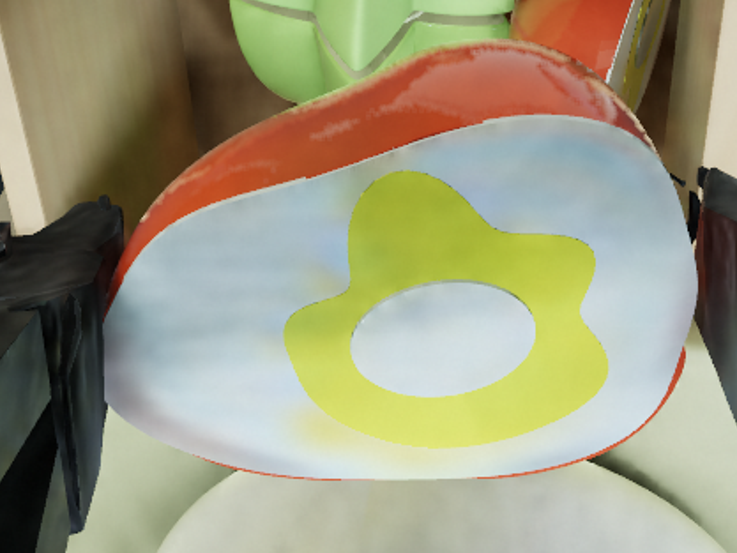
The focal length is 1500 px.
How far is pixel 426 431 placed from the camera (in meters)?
0.14

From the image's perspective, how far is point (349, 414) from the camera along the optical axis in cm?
14.1

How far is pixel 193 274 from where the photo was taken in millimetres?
125

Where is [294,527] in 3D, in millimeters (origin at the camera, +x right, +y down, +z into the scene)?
(-10, 35, 212)

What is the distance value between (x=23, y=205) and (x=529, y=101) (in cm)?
13.3

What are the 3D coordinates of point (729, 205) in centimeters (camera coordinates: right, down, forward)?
(3.1, -0.6, 13.0)

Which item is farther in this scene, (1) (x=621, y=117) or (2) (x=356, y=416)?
(2) (x=356, y=416)

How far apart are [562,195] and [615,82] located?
127mm

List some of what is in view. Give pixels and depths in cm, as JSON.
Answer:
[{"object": "halved red toy", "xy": [246, 325], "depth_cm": 13.0}]

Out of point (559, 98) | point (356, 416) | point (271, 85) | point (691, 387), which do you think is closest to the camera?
point (559, 98)

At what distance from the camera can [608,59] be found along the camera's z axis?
0.768 feet

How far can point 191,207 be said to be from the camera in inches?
4.80

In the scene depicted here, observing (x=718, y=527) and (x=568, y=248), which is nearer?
(x=568, y=248)

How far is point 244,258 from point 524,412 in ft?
0.11

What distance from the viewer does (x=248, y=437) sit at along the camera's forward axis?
0.468 feet

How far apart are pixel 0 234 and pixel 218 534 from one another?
106 millimetres

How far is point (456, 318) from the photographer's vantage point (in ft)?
0.43

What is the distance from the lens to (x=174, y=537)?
23.4 cm
